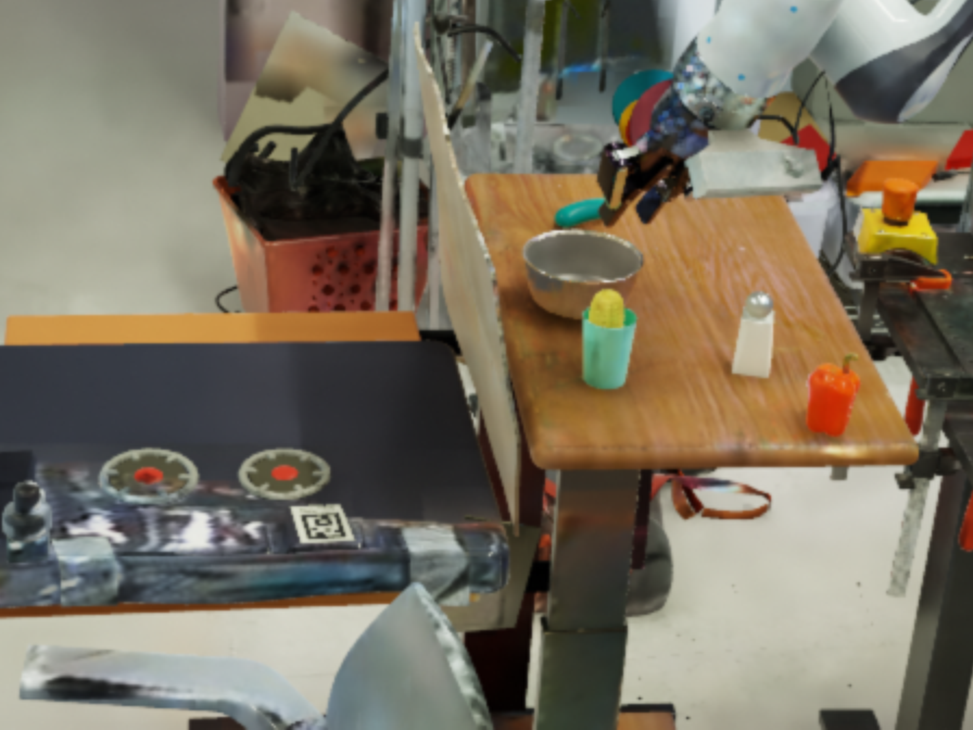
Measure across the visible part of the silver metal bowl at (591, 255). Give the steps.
Actual size ≈ 10.9 cm
Opposite edges: (525, 274), (637, 274)
Apparent size = 637 - 525 = 112 px
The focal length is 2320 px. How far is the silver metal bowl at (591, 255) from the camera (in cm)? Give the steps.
Distance from the camera = focal length · actual size / apparent size = 2320 · 10.9 / 112 = 225.8 cm
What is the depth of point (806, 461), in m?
2.071
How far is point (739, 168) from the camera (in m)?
2.014
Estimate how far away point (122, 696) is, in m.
1.818
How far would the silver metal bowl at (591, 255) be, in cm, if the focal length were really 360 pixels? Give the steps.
Distance from the camera = focal length · actual size / apparent size = 360 · 10.9 / 112 = 35.0 cm
